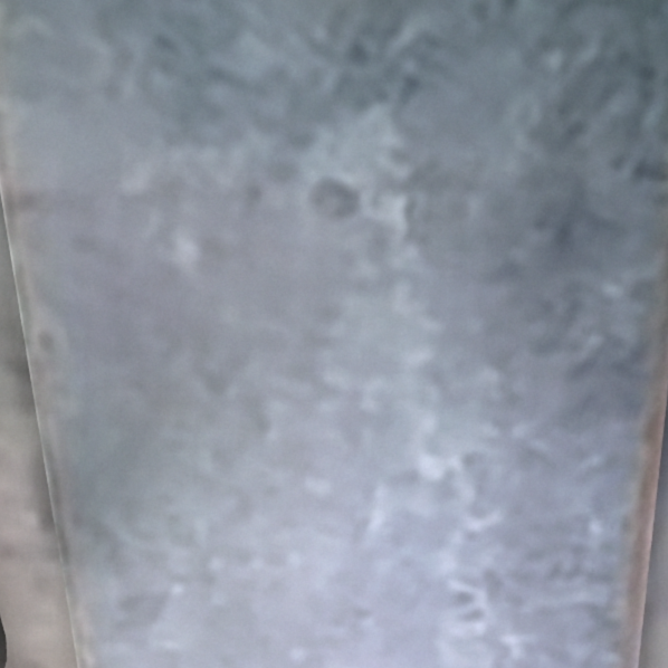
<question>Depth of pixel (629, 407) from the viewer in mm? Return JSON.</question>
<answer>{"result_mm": 100}</answer>
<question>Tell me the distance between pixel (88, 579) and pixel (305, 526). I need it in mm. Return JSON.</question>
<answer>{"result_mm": 34}</answer>
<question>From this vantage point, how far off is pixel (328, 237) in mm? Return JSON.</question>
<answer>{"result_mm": 92}</answer>
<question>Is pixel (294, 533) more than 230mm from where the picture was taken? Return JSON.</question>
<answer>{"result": false}</answer>
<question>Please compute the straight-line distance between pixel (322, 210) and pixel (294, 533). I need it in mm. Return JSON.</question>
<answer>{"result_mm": 49}</answer>
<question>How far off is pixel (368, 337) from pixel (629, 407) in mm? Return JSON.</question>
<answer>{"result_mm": 40}</answer>
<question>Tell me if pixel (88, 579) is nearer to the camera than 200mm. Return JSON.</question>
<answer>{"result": true}</answer>
